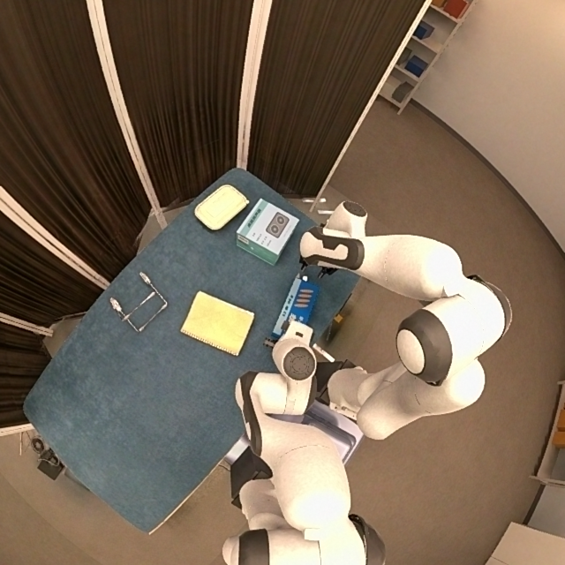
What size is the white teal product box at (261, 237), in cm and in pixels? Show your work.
Real size ~ 19.5 cm
Opposite edges: (252, 254), (278, 208)
Apparent size = sqrt((278 - 252)**2 + (254 - 208)**2) = 53 px
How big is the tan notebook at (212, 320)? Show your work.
Real size ~ 20.6 cm
Opposite edges: (189, 311), (246, 335)
Apparent size = sqrt((246 - 189)**2 + (335 - 311)**2) = 62 px
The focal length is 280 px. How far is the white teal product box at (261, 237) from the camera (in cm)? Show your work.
Distance from the camera = focal length * real size / apparent size = 280 * 19.5 / 53 = 103.0 cm
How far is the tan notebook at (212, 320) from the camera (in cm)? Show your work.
Distance from the camera = focal length * real size / apparent size = 280 * 20.6 / 62 = 93.0 cm
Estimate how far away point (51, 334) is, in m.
1.372
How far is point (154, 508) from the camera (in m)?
0.683
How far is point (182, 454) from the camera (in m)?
0.772
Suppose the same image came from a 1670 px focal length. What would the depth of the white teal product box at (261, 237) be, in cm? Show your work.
Distance from the camera = focal length * real size / apparent size = 1670 * 19.5 / 53 = 614.4 cm
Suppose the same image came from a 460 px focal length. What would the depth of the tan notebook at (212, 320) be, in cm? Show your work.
Distance from the camera = focal length * real size / apparent size = 460 * 20.6 / 62 = 152.8 cm
